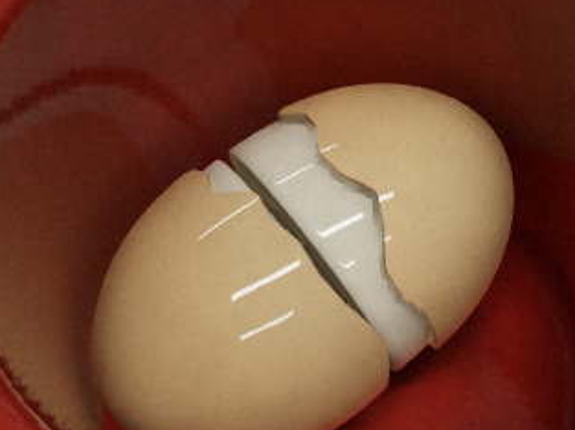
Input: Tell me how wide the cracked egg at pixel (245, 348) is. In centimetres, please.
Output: About 4.0 cm
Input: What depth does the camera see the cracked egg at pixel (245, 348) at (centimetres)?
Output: About 15.4 cm
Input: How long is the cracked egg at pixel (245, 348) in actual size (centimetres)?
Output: About 6.7 cm
